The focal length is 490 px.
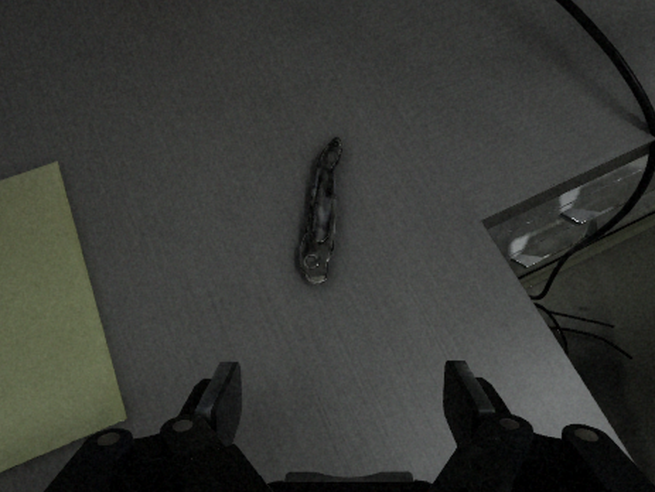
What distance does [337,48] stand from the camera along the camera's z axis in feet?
1.444

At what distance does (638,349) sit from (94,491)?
1439 mm

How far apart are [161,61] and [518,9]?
1.077ft

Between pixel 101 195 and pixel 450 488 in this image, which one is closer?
pixel 450 488

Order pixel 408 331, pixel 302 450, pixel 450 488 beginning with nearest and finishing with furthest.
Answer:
pixel 450 488 → pixel 302 450 → pixel 408 331

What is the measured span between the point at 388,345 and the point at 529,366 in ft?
0.325

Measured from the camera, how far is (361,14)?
17.87 inches

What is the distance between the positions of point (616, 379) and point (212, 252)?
1222mm

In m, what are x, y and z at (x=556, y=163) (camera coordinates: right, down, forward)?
(0.186, -0.067, 0.400)

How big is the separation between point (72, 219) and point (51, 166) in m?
0.053

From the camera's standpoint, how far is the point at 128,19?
451 mm

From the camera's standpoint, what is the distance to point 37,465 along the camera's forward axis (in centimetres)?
32.0

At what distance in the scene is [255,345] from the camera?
1.140 ft

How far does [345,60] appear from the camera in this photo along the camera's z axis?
436 mm

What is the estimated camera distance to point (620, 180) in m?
0.655

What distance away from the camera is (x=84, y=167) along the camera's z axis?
1.302ft

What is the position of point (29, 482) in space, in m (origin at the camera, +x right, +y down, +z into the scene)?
(-0.190, 0.151, 0.317)

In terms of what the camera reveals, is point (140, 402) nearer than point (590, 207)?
Yes

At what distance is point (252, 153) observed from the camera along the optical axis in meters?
0.402

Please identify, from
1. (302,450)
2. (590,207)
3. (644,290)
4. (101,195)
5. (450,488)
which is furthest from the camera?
(644,290)

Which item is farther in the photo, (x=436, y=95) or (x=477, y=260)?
(x=436, y=95)

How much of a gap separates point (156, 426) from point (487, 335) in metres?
0.235

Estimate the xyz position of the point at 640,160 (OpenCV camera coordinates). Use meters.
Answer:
(0.383, -0.105, 0.603)
